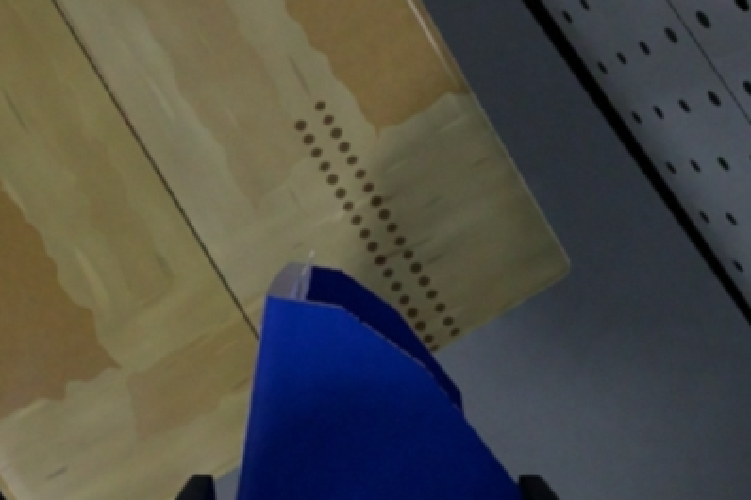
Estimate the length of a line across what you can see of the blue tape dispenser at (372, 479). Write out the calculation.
True size ≈ 3.6 cm
Edge pixels: (238, 479), (513, 479)
Size in pixels = 513 − 238 = 275 px
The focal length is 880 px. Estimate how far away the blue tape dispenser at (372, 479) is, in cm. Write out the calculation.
Distance from the camera = focal length × true size / size in pixels = 880 × 3.6 / 275 = 11.5 cm
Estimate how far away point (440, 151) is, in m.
0.207
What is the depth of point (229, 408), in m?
0.211
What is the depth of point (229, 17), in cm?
20.5
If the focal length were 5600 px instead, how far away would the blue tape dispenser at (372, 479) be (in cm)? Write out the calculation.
Distance from the camera = focal length × true size / size in pixels = 5600 × 3.6 / 275 = 73.3 cm
